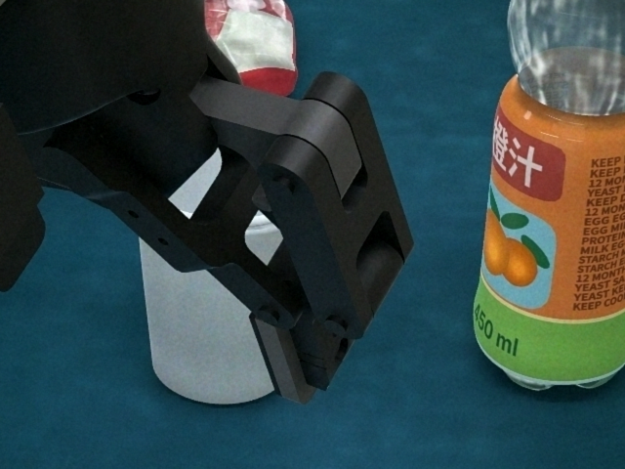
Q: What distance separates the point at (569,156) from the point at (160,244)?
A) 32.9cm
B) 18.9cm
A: A
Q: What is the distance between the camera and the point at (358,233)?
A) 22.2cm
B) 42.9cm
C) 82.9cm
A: B
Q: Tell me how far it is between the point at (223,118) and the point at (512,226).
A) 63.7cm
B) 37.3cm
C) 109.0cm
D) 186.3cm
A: B
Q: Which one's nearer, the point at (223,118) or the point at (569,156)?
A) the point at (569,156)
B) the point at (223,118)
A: B
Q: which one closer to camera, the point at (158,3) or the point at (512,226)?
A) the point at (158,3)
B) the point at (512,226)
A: A
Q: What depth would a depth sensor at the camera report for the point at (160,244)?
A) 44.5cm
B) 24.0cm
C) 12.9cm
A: A
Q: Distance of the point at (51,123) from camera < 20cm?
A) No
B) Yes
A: A
